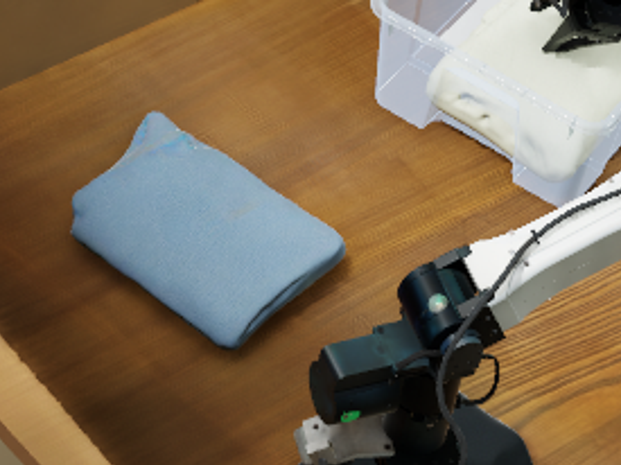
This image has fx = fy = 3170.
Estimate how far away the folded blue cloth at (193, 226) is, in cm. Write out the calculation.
True size ≈ 22.3 cm
Opposite edges: (113, 166), (291, 300)
Size in the image = √((291 − 113)² + (300 − 166)²) = 223 px
Depth = focal length × true size ÷ size in the image = 3170 × 22.3 ÷ 223 = 317.0 cm
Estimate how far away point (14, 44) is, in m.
3.105
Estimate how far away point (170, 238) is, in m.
2.990
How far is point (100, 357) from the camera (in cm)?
293.7
